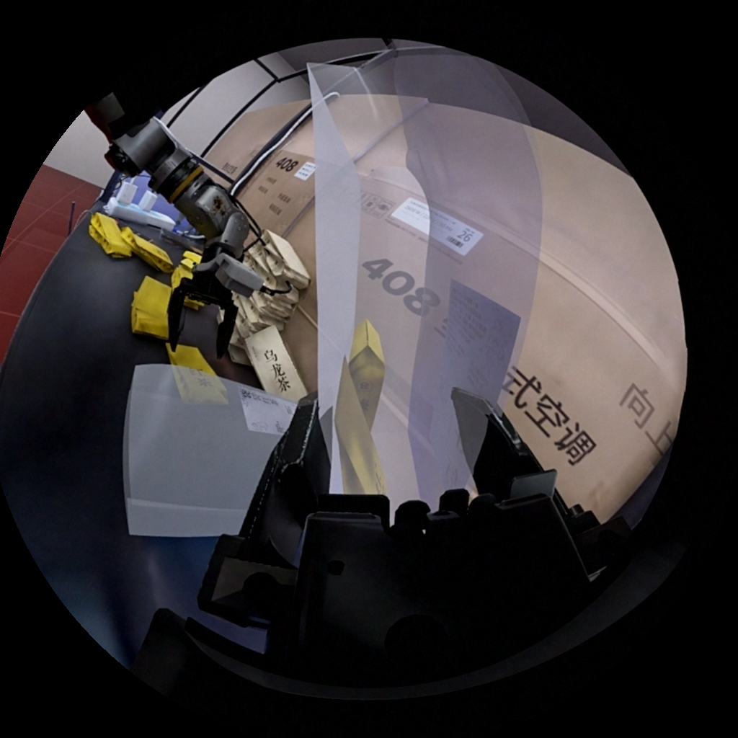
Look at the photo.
Say the depth of the yellow sachet at <111, 233>. I need it in cm. Approximately 28.4 cm.
Say the depth of the single beige sachet at <277, 375>. I need it in cm. Approximately 38.1 cm.
Say the depth of the white sachet at <274, 241>. I need it in cm. Approximately 39.3 cm.
Say the depth of pixel <105, 396>. I need it in cm. Approximately 17.1 cm.
Say the depth of pixel <618, 450>. I need it in cm. Approximately 19.3 cm.
